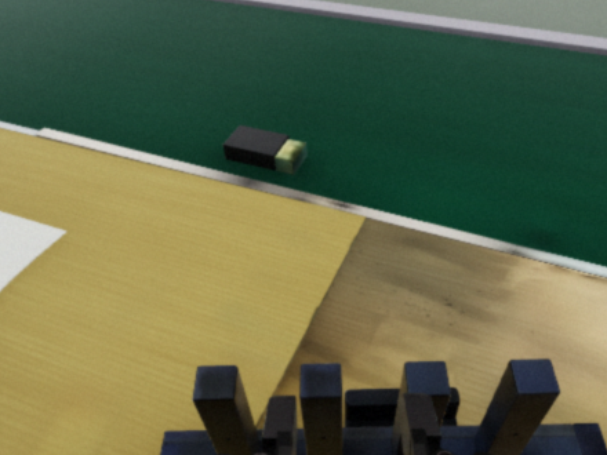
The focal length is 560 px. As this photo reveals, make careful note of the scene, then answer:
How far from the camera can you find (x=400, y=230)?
0.455 m

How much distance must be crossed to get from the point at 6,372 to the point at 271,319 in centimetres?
17.7

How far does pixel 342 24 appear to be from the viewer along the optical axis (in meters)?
0.744

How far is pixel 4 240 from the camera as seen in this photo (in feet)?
1.521

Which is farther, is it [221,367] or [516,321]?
[516,321]

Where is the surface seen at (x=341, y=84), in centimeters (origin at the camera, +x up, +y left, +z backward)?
(16.0, -4.3, -63.3)

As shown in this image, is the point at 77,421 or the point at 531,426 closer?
the point at 531,426

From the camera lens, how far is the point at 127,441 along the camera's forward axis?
33.4 centimetres

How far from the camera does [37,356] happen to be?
0.381 metres

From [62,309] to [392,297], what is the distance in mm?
239

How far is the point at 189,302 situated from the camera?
0.408 m

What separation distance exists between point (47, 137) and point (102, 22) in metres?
0.277

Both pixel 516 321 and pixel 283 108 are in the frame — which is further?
pixel 283 108

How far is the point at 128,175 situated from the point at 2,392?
0.727 feet

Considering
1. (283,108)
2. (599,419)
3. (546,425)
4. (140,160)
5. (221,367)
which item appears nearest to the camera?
(221,367)

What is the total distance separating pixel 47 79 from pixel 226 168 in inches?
11.55

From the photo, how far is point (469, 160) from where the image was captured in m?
0.524

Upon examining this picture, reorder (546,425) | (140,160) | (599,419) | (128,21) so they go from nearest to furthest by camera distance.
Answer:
(546,425)
(599,419)
(140,160)
(128,21)

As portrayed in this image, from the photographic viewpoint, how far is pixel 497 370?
0.359 metres

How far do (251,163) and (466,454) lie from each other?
1.116 ft

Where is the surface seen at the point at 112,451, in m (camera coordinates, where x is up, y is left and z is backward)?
(-0.132, 0.112, -0.330)

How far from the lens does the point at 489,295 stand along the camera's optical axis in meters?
0.403

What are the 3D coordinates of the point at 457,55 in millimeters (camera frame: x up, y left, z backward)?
(204, -183, -669)
